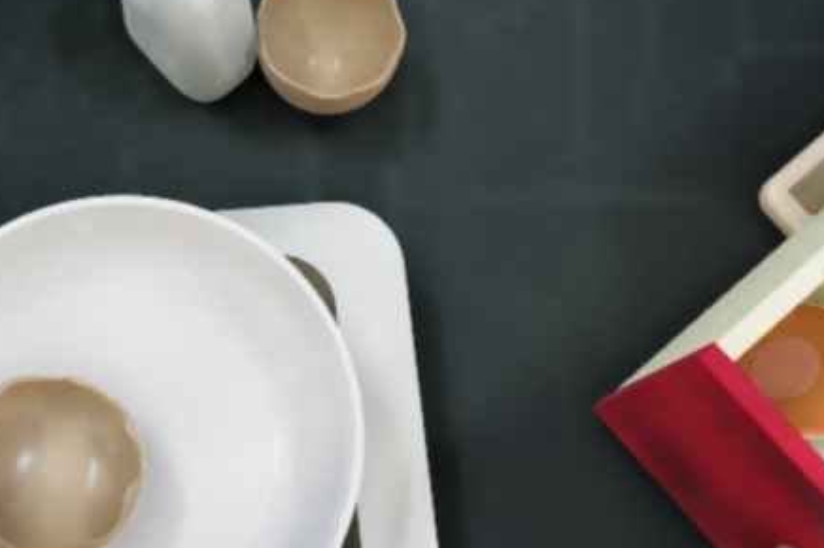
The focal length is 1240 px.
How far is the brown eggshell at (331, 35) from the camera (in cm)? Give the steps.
Real size ≈ 4.2 cm
Opposite edges: (259, 60), (400, 13)
Size in the image = √((400 - 259)² + (60 - 13)²) = 149 px
Depth = focal length × real size / size in the image = 1240 × 4.2 / 149 = 35.0 cm
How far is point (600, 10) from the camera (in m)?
0.389
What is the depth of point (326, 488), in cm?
30.5
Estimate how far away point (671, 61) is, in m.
0.386
